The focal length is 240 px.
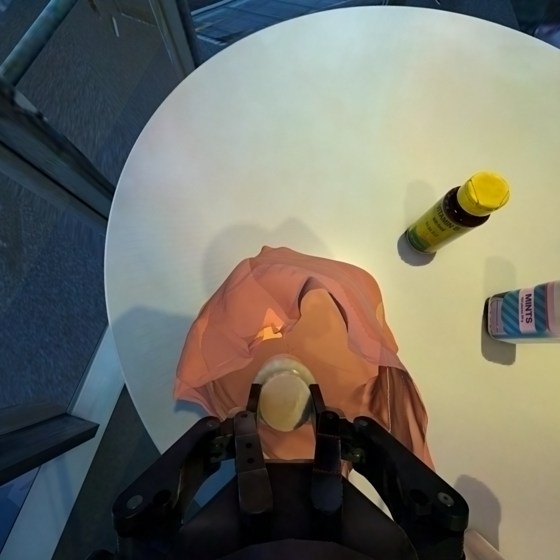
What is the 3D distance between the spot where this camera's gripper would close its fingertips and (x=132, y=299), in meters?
0.235

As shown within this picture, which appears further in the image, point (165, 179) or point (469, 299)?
point (165, 179)

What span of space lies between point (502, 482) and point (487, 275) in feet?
0.776

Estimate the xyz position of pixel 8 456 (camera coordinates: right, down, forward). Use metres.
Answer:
(-0.931, 0.607, 0.820)

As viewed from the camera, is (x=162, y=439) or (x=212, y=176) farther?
(x=212, y=176)

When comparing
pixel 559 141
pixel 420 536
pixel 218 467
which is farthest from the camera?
pixel 559 141

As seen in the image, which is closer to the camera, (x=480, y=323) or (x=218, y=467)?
(x=218, y=467)

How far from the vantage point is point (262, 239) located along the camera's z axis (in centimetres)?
33.0

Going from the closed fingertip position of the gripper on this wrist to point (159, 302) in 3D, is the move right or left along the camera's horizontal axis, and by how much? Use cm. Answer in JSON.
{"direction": "left", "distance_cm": 15.7}

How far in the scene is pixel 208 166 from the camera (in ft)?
1.182

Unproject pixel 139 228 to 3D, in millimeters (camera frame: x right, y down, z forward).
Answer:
(-195, -72, 332)

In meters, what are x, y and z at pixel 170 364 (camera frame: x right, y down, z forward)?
(-0.131, 0.101, 0.287)

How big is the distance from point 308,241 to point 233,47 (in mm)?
395

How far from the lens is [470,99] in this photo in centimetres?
40.1

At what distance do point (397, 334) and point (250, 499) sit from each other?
265mm

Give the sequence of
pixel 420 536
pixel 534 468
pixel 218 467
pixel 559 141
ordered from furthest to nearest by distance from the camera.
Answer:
1. pixel 559 141
2. pixel 534 468
3. pixel 218 467
4. pixel 420 536

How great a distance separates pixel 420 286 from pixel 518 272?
0.449ft

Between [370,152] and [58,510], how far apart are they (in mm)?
1851

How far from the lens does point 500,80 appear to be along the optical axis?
1.358 ft

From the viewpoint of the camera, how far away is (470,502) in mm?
254

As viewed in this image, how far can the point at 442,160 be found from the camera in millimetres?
369

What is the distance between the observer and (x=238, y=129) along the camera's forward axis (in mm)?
379

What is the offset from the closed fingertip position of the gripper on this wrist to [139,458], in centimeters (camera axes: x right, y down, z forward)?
(-68.6, 77.6, 97.4)

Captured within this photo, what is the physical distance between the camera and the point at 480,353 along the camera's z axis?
0.965ft

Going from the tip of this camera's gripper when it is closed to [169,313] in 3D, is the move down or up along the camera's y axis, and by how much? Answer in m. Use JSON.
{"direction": "up", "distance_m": 0.050}

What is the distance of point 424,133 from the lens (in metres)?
0.382

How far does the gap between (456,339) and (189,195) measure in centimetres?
40.6
